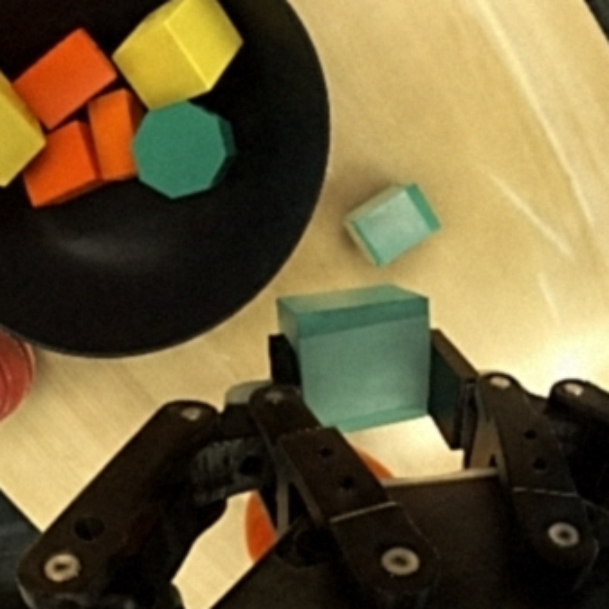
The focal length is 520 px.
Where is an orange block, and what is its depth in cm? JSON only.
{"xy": [63, 72], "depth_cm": 18.3}
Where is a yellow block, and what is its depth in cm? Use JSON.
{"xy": [168, 44], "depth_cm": 17.3}
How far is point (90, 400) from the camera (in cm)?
27.2
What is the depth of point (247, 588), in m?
0.068
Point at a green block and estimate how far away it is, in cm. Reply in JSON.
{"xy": [348, 334], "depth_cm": 14.0}
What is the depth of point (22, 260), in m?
0.223
